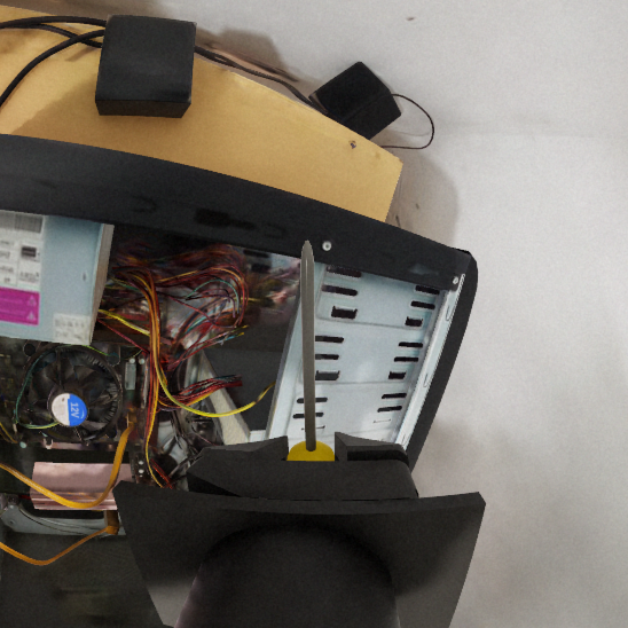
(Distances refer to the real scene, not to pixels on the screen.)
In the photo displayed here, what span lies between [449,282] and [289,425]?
15.2 cm

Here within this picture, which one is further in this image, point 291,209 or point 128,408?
point 128,408

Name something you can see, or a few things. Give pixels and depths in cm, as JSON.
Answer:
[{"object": "black cable", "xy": [71, 20], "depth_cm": 18.6}, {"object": "black speaker", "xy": [142, 73], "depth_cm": 20.2}, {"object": "yellow cable", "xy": [34, 486], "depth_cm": 19.9}]

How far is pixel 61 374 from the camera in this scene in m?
0.23

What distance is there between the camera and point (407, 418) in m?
0.27

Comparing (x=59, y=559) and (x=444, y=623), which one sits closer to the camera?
(x=444, y=623)

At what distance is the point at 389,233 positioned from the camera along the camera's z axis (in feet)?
0.68

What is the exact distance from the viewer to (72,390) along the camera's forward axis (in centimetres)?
23.7

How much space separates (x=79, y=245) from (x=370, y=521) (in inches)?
6.21

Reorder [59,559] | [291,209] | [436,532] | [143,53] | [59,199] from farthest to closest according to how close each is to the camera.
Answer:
[59,559] > [143,53] > [291,209] > [59,199] > [436,532]

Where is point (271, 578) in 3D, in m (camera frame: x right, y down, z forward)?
(-0.010, 0.056, 0.062)

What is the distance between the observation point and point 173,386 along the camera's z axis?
33.6cm

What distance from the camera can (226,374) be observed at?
29.6 centimetres

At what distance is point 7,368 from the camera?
24.1 cm

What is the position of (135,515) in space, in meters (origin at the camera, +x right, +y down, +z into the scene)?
(-0.051, 0.057, 0.084)

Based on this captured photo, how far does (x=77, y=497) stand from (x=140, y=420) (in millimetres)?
105

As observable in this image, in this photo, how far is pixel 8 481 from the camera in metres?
0.21

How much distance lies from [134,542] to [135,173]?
0.14 meters
